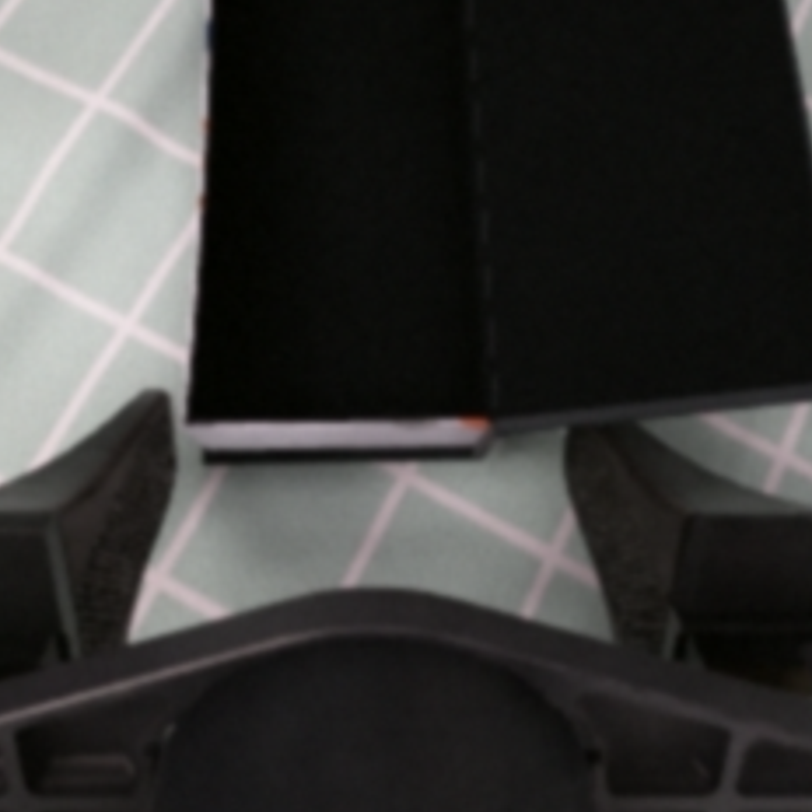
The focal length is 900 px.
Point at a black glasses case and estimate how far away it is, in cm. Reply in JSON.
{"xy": [421, 141], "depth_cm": 23.7}
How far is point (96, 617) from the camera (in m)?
0.148
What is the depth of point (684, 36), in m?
0.185
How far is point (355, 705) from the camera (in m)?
0.098
